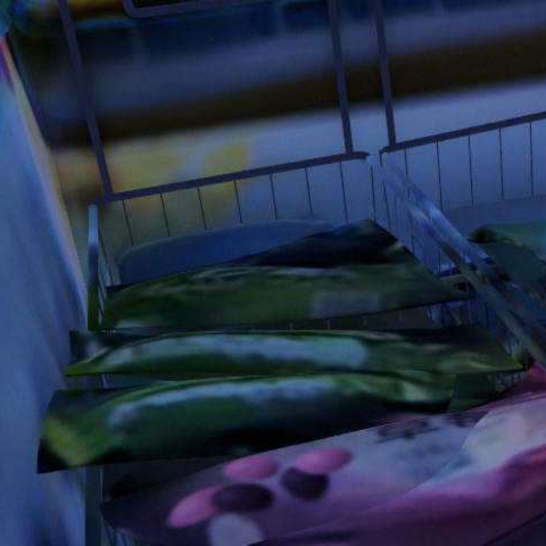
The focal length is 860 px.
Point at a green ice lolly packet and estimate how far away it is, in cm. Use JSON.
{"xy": [350, 350], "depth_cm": 35.5}
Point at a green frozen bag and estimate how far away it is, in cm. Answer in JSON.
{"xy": [317, 262], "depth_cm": 43.3}
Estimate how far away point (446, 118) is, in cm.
59.4
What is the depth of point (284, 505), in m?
0.256
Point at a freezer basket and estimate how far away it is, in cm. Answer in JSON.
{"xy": [92, 319], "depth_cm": 40.4}
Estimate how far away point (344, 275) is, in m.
0.413
